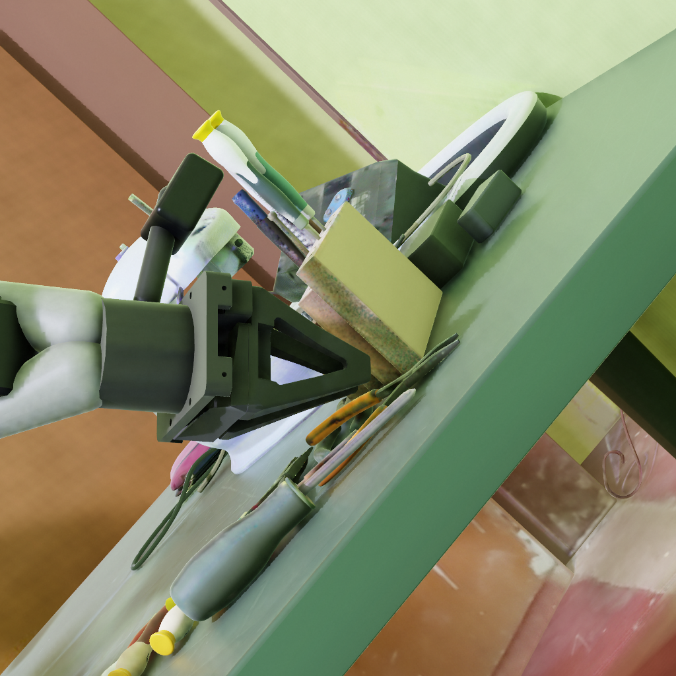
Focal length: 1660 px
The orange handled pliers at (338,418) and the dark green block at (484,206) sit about 0.7 feet from each other.
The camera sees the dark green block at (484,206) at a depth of 3.6 feet.
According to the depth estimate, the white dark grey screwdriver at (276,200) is 3.2 feet from the camera.
